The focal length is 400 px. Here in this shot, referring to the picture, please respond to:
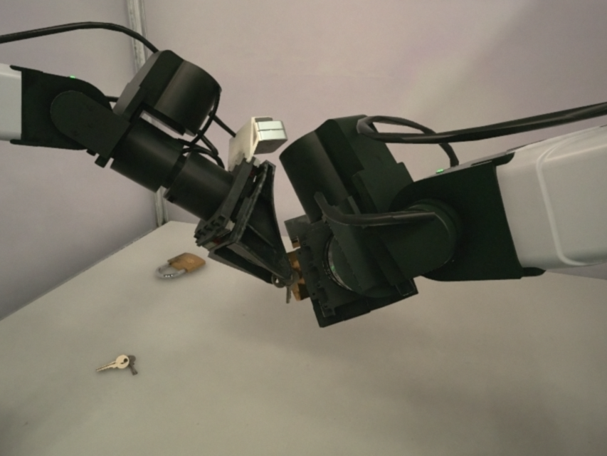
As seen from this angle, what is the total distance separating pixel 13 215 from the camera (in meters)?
0.737

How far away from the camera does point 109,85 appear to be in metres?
0.931

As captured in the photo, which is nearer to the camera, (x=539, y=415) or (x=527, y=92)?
(x=539, y=415)

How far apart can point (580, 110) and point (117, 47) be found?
1.032m

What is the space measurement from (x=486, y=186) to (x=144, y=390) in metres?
0.513

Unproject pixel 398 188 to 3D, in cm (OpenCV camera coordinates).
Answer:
(6.2, -2.6, 26.1)

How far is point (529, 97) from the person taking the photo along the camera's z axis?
2.621ft

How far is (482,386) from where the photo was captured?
0.557 meters

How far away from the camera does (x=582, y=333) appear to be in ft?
2.221

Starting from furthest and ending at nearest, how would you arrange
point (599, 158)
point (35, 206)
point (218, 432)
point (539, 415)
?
point (35, 206)
point (539, 415)
point (218, 432)
point (599, 158)

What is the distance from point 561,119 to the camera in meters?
0.177

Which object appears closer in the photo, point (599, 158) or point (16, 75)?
point (599, 158)

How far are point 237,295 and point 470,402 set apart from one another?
0.424m

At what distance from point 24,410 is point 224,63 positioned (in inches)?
31.14

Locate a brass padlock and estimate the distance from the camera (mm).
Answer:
(188,265), 830 mm

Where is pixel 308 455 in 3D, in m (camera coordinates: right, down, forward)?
(0.005, 0.256, 0.448)

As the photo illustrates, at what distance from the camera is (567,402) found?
1.756 ft

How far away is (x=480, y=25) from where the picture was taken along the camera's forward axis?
2.549 feet
